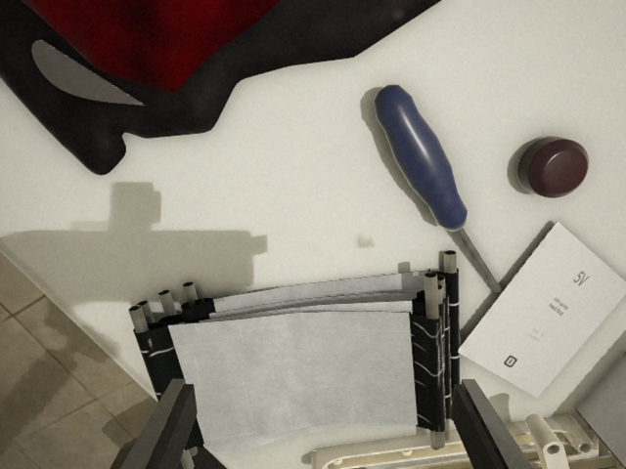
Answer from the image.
direct distance the dark brown lid at (542,161)–the white rectangular slab at (556,317) (meters): 0.15
straight-line distance the blue handled screwdriver at (405,144) to the grey fabric panel at (295,374) (meters): 0.22
range the spot at (23,131) to the spot at (379,392) (meters): 0.36
less depth (the grey fabric panel at (295,374) vs the blue handled screwdriver at (405,144)): blue handled screwdriver
range to the dark brown lid at (542,161) (meters): 0.28
